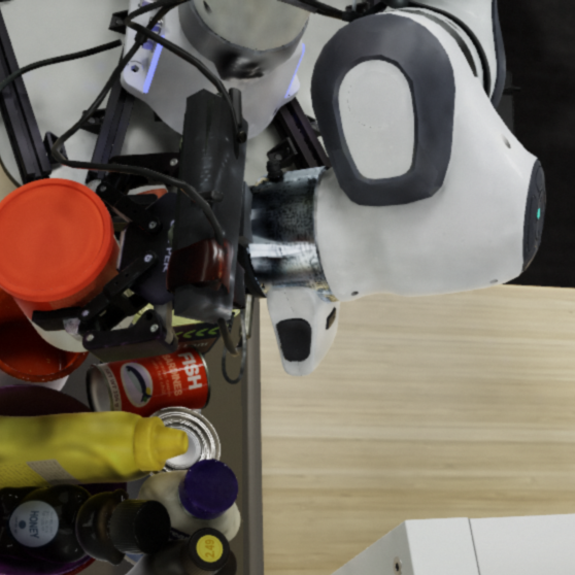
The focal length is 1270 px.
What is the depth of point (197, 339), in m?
1.049
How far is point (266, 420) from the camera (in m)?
1.129
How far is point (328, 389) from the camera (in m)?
1.159
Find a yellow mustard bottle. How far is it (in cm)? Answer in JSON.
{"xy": [28, 454], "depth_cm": 94.1}
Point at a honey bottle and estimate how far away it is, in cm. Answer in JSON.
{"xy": [72, 512], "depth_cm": 94.2}
